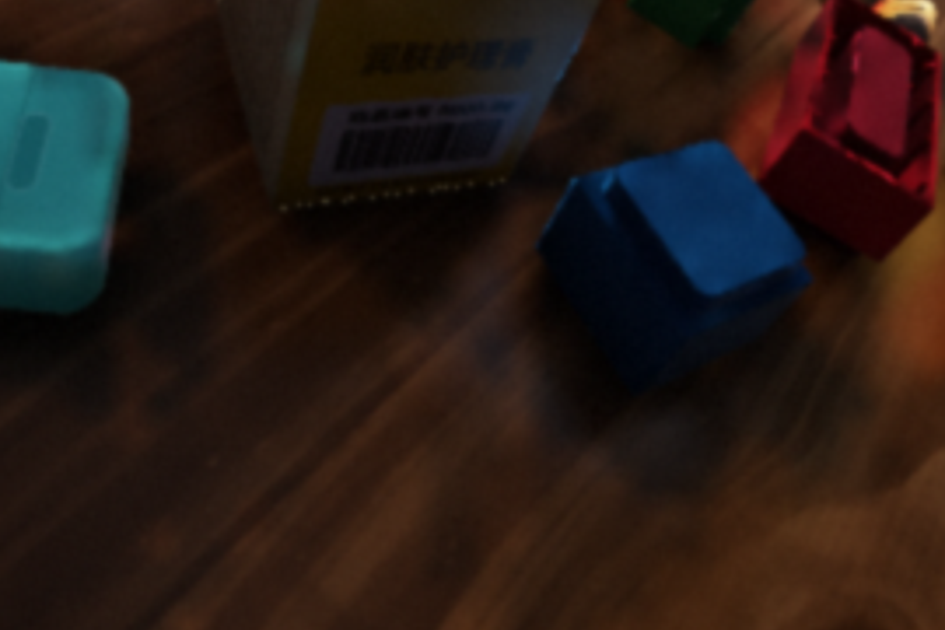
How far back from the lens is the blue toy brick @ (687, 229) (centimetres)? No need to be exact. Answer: Approximately 14 cm
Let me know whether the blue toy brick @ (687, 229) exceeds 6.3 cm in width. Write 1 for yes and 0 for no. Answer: 0
